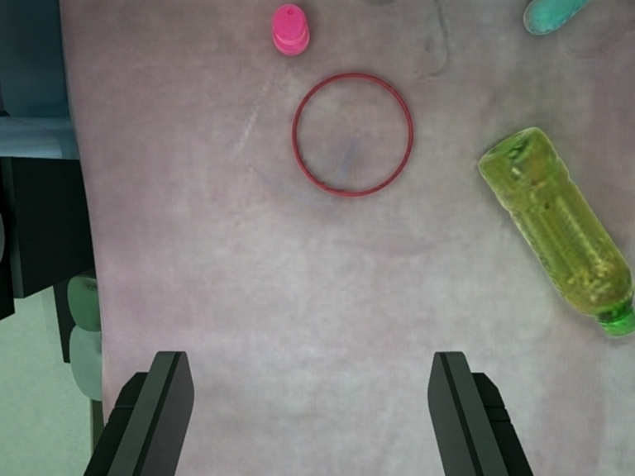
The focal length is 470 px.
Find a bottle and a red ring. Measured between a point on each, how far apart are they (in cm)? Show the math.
Bottle: at (527, 164), depth ~ 39.3 cm
Red ring: at (328, 189), depth ~ 44.9 cm
Gap across the image ~ 16.7 cm
Depth gap = 44.9 - 39.3 = 5.6 cm
Distance = sqrt(gap across the image**2 + depth gap**2) = sqrt(16.7**2 + 5.6**2) = 17.6 cm
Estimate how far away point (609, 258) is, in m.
0.408
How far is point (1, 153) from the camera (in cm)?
78.7
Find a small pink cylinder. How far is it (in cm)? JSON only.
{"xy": [284, 28], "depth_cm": 38.6}
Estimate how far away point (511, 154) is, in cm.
39.5
